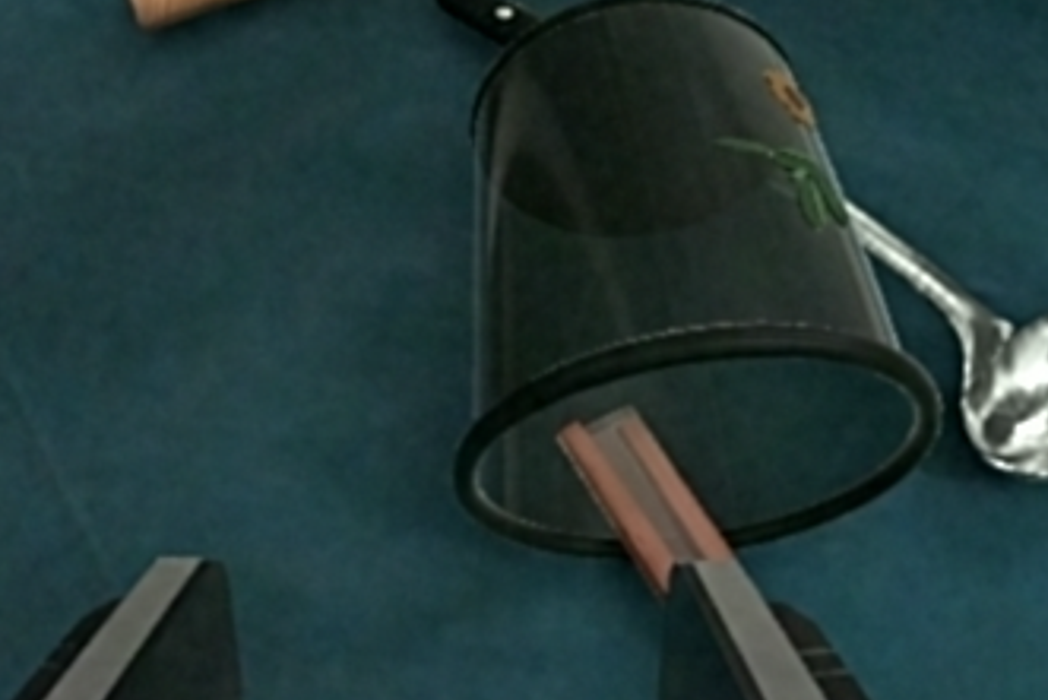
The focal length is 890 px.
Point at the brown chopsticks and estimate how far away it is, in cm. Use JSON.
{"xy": [609, 460], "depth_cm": 20.3}
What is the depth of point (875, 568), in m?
0.210
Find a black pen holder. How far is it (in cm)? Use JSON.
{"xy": [625, 156], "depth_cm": 15.4}
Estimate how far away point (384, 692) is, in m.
0.198
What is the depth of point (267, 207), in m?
0.254
